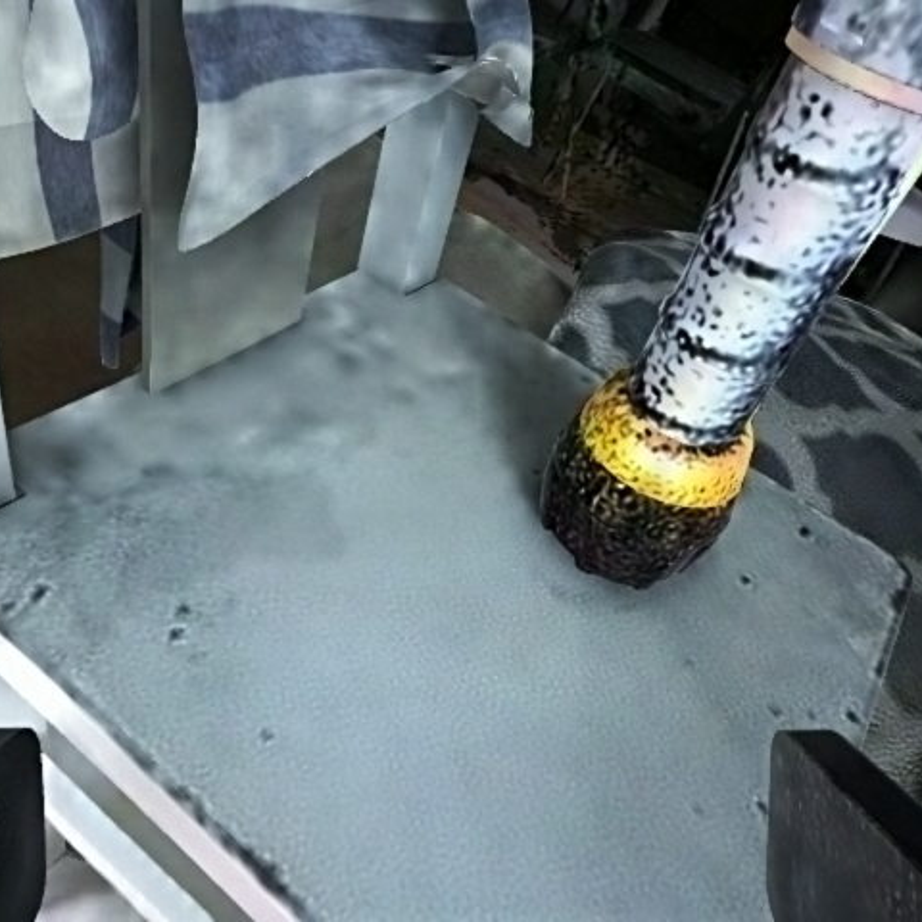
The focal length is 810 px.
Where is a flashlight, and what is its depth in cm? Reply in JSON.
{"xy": [742, 296], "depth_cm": 22.6}
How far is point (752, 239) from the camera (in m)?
0.218
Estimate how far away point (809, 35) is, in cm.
19.0
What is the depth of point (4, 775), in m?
0.082
